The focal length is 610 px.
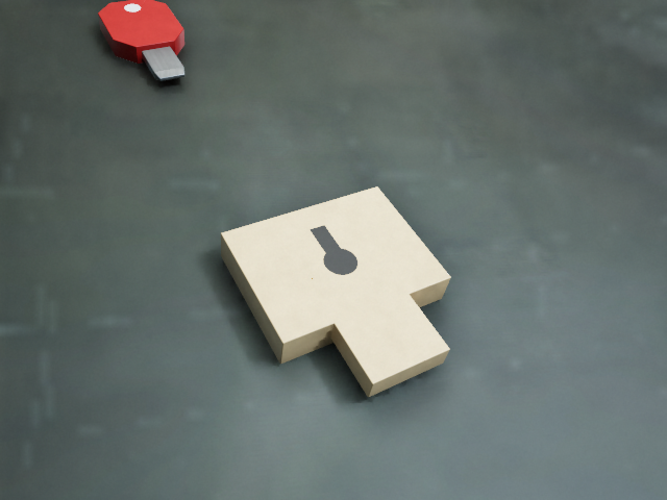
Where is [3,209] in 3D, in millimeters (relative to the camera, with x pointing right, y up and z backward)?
(-91, 11, -169)

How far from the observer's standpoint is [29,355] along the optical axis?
14.1 cm

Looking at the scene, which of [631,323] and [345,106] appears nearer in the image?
[631,323]

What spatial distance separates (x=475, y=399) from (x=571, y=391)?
0.026m

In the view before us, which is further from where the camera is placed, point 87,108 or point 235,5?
point 235,5

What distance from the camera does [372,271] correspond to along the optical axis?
0.158m

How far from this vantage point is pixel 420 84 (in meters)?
0.236

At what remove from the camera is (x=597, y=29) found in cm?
28.6

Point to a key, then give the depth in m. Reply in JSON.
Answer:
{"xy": [146, 38], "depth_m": 0.220}

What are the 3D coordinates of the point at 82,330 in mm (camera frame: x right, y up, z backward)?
(-60, -19, -147)

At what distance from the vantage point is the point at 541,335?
164 millimetres

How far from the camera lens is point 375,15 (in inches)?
10.55

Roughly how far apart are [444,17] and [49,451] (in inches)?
9.22

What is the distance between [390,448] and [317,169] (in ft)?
0.306

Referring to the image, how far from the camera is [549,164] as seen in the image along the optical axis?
8.42 inches

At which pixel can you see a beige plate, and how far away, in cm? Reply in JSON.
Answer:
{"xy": [347, 251], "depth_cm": 16.2}

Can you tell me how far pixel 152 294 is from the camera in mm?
157

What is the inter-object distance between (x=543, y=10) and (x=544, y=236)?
15.4 cm

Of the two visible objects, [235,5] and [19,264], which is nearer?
[19,264]
